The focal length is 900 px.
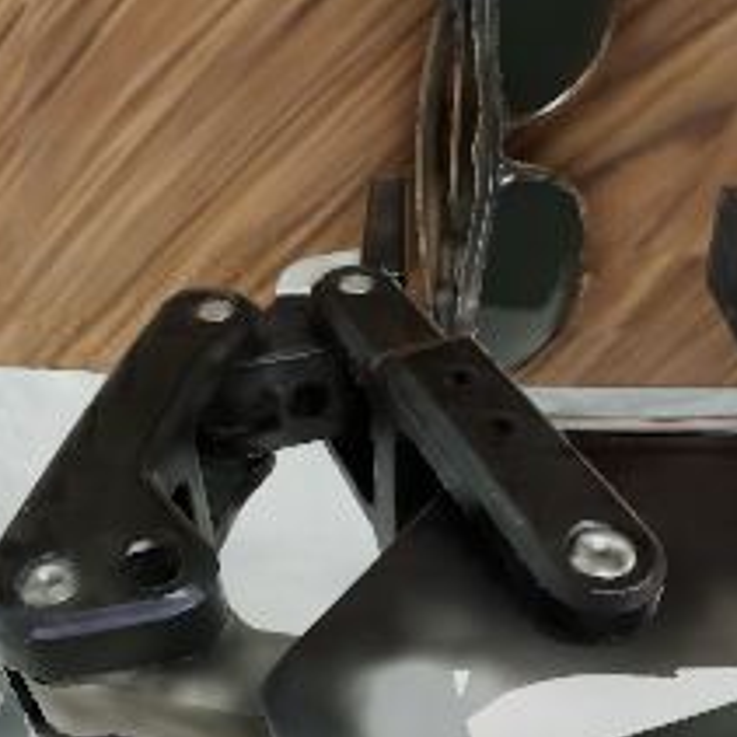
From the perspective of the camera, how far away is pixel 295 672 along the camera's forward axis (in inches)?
2.88

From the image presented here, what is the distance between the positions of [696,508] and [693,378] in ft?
0.596

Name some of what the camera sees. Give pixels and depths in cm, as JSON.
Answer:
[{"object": "sunglasses", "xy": [518, 228], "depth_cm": 20.5}]

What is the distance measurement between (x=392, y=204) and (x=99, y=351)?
0.468 feet

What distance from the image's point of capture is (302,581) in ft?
2.092

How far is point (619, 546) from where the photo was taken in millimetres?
74

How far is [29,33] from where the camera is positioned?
205 millimetres

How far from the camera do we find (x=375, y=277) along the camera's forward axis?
0.121 meters

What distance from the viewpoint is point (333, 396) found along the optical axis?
0.400ft

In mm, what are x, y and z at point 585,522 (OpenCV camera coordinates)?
(19, 14, 77)

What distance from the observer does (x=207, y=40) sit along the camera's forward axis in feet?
0.675

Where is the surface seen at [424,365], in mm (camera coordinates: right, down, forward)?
(6, 0, 97)

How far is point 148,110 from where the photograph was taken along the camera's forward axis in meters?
0.216
